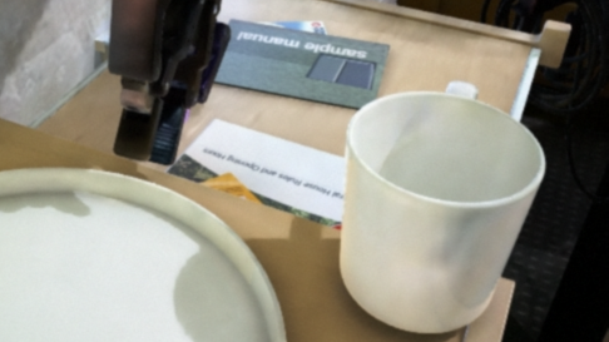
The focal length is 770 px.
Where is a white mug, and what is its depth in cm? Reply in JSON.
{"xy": [415, 198], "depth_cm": 33.2}
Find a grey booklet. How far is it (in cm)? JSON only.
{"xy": [331, 67], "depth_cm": 67.4}
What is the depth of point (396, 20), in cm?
75.3
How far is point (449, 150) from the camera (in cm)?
41.2
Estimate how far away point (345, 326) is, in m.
0.399
